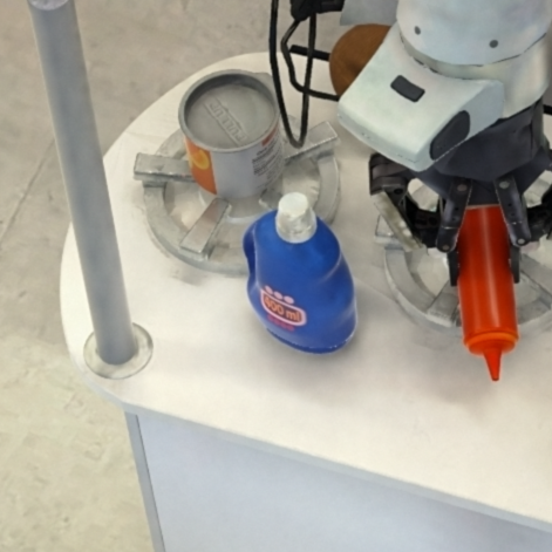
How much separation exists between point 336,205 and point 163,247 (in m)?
0.12

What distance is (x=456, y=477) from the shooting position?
1.76 meters

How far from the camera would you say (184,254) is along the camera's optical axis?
1.85 m

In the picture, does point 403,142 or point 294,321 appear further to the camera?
point 294,321

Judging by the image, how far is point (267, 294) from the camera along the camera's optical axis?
1.78m

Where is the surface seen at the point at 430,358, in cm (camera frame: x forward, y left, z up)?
(180.9, -9.8, -5.2)

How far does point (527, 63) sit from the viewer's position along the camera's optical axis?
5.264 ft

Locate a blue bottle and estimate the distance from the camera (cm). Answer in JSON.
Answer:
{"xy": [325, 322], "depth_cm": 178.0}

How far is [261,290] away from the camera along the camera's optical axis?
1783mm

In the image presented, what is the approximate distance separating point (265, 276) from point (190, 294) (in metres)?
0.10

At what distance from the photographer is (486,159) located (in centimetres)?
166.1

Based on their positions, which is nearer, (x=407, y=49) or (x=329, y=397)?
(x=407, y=49)

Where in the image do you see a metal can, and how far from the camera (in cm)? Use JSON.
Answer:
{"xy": [210, 171], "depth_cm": 184.4}

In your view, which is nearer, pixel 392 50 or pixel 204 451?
pixel 392 50

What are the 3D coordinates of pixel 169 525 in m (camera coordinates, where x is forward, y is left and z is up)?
(1.937, 0.073, -0.170)

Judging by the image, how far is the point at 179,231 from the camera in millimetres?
1868

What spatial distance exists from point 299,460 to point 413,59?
11.78 inches

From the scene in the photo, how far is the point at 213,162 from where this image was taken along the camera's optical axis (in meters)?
1.83

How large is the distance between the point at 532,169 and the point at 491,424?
0.17 meters
